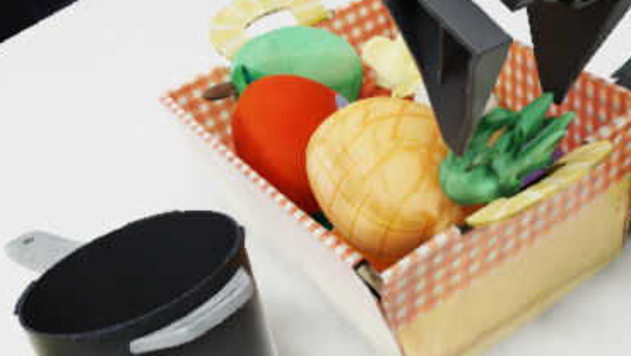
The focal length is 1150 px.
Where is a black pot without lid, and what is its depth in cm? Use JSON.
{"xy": [149, 319], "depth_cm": 52.7}
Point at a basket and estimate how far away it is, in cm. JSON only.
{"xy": [532, 242], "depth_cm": 58.2}
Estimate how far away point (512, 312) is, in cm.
59.7
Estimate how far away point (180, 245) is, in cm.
63.5
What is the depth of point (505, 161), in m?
0.54
